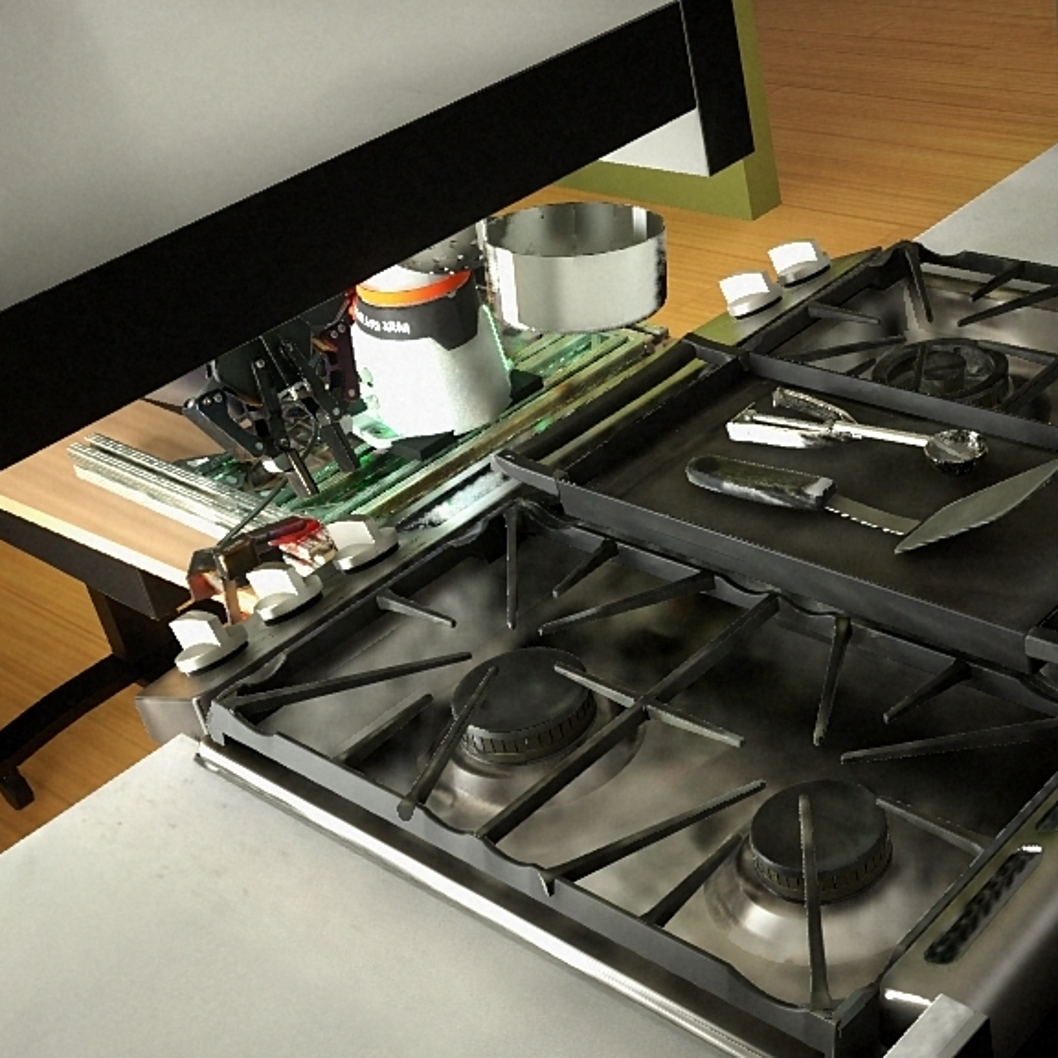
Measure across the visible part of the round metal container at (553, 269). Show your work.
Actual span ≈ 7.1 cm
Opposite edges: (484, 269), (666, 269)
Apparent span = 666 - 484 = 182 px
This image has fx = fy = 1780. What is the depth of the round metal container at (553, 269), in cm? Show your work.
Distance = focal length × actual span / apparent span = 1780 × 7.1 / 182 = 69.4 cm
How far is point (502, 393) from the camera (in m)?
1.820
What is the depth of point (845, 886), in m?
0.984
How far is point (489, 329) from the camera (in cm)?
182.5
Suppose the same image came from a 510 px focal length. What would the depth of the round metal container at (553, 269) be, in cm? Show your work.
Distance = focal length × actual span / apparent span = 510 × 7.1 / 182 = 19.9 cm
